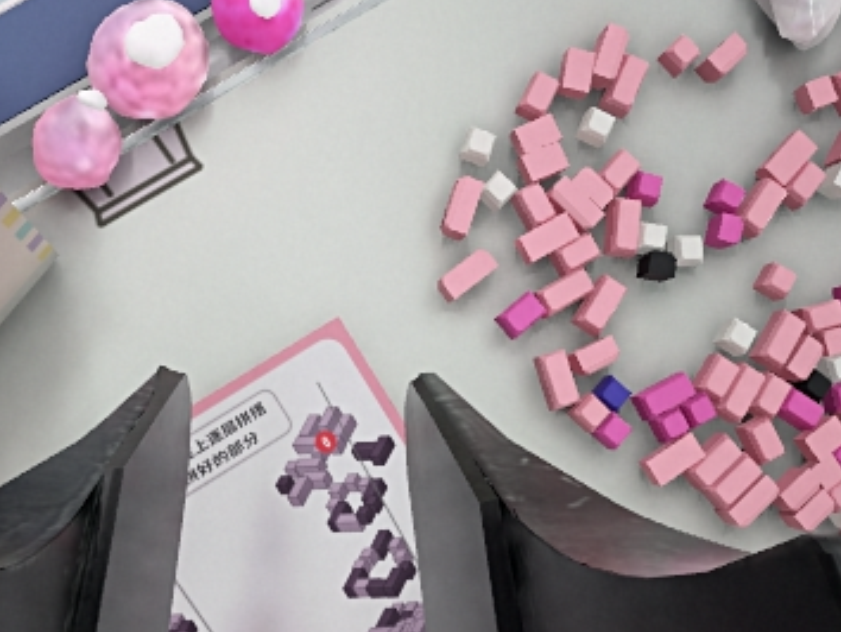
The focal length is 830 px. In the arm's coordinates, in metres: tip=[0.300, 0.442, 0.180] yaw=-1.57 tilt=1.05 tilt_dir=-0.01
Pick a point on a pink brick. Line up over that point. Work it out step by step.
Pink brick: at (614, 96)
Spot straight below the gripper: (281, 394)
Error right in the image ≈ 0.097 m
Error up in the image ≈ 0.090 m
Image right, in the arm's axes = (cos(yaw), sin(yaw)) = (cos(-1.57), sin(-1.57)) = (0.001, -1.000)
Image up, in the arm's axes = (-sin(yaw), cos(yaw)) = (1.000, 0.001)
Move = error right × image right + error up × image up = 0.097 × (0.001, -1.000) + 0.090 × (1.000, 0.001) = (0.090, -0.097) m
Target = tip + move = (0.300, 0.442) + (0.090, -0.097) = (0.390, 0.345) m
Distance to move = √(0.090² + (-0.097)²) = 0.132 m
Lined up to begin with (within 0.02 m)? 0.132 ≥ 0.02, so no
